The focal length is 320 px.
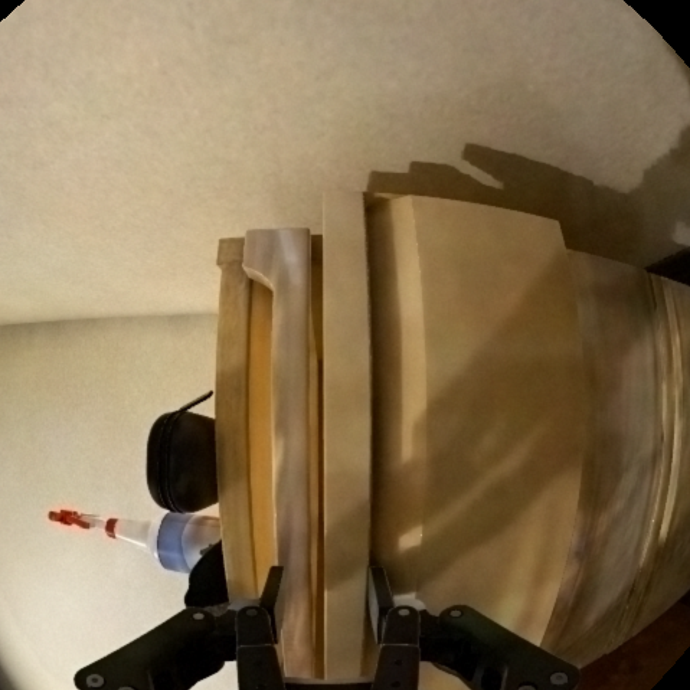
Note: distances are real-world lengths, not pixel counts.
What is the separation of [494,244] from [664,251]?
0.459 meters

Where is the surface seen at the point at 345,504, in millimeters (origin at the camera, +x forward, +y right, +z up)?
(120, 1, -65)

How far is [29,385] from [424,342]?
1171 mm

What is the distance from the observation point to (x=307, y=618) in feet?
0.441

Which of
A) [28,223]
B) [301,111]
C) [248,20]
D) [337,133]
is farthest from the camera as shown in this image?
[28,223]

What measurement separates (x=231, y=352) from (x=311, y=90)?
0.182 metres

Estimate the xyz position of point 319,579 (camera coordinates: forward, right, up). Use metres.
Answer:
(0.373, -0.032, -0.335)

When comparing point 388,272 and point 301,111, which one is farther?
point 301,111

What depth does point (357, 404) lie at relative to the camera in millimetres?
127

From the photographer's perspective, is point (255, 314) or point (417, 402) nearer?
point (417, 402)

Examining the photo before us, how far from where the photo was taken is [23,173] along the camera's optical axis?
16.4cm

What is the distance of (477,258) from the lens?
14.1 centimetres

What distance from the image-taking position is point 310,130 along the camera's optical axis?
20.8 centimetres

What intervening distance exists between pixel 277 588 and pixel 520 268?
18.5cm

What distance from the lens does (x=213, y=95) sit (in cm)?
16.1

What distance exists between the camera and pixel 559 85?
0.439 ft

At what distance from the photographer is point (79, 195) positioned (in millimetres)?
229
